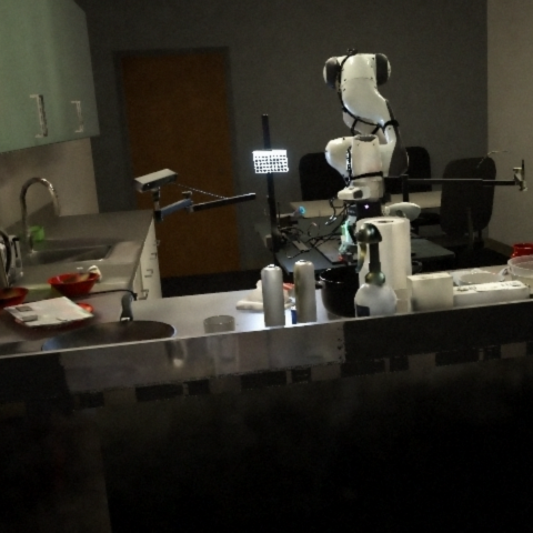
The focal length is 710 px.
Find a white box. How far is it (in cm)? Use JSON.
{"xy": [425, 289], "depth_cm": 166.2}
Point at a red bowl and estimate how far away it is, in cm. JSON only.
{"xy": [14, 298], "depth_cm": 221.7}
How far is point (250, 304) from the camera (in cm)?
211.6
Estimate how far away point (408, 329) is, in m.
1.65
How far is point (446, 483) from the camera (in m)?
1.92
